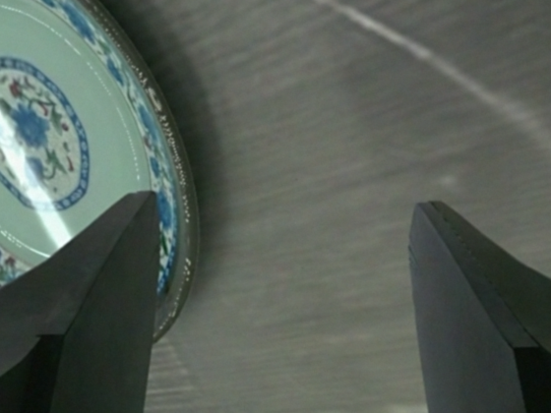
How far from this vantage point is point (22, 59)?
272 millimetres

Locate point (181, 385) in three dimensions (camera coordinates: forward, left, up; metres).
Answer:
(0.316, 0.033, -0.063)

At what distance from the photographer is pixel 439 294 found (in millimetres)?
129

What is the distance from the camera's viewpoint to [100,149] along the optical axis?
0.894ft

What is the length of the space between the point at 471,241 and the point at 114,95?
157 mm

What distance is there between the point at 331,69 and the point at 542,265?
7.1 cm

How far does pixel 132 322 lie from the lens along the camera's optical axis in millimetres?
128

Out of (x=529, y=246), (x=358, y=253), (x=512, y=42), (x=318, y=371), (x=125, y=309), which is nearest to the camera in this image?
(x=125, y=309)

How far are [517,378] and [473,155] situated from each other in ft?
0.426

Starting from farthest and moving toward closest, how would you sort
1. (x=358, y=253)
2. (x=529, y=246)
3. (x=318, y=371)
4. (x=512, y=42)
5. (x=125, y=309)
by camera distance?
(x=318, y=371), (x=358, y=253), (x=529, y=246), (x=512, y=42), (x=125, y=309)

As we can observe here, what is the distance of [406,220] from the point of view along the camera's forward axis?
0.231m

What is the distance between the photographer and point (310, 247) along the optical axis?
253mm

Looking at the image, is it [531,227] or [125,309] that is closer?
[125,309]

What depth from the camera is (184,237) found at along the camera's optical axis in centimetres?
25.0

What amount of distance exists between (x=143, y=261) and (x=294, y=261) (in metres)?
0.125

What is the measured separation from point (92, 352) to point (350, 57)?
0.434ft

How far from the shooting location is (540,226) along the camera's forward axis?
0.211 meters

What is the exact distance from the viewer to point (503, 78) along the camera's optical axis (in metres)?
0.198

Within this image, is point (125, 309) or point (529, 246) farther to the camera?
point (529, 246)

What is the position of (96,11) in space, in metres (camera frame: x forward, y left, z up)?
(0.227, 0.047, 0.051)

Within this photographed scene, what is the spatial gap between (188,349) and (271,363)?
34 mm

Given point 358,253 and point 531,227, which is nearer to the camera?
point 531,227

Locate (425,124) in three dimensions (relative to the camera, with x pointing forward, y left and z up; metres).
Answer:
(0.215, -0.037, 0.020)
